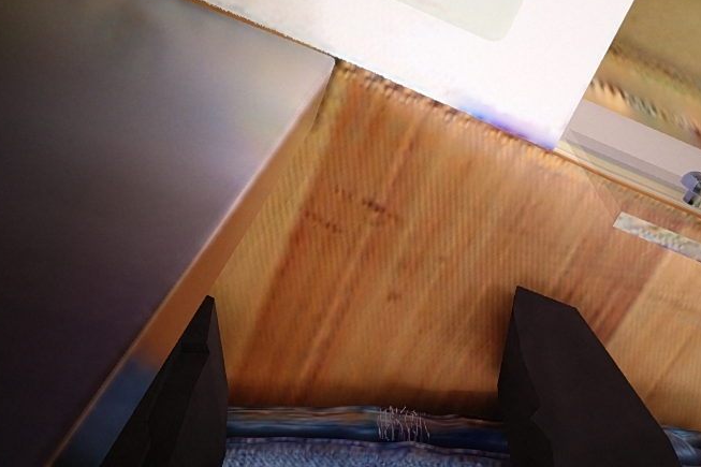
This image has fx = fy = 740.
Tool tip moves 200 millimetres along its heading. Still short of the surface at (700, 83) afterwards?
Answer:
No.
Where does the surface at (700, 83) sit, left or right, with respect to the gripper?
Answer:
The surface at (700, 83) lies to the gripper's right.
by how far is the surface at (700, 83) above or below the gripper axis in the wrist cam image
Answer:
Measured in the wrist cam image, the surface at (700, 83)'s vertical distance from the end effector's aim line is 15 millimetres up.
